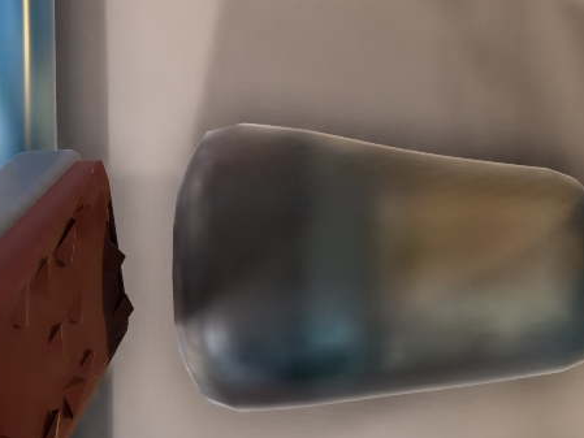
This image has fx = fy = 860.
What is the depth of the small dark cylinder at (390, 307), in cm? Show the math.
Real size ~ 2.2 cm
Opposite edges: (390, 146), (390, 395)
Size in pixels = 395 - 146 = 249 px
Depth = focal length * real size / size in pixels = 860 * 2.2 / 249 = 7.6 cm
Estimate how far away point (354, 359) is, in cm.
7.1
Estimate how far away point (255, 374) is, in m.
0.070
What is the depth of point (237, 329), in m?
0.068
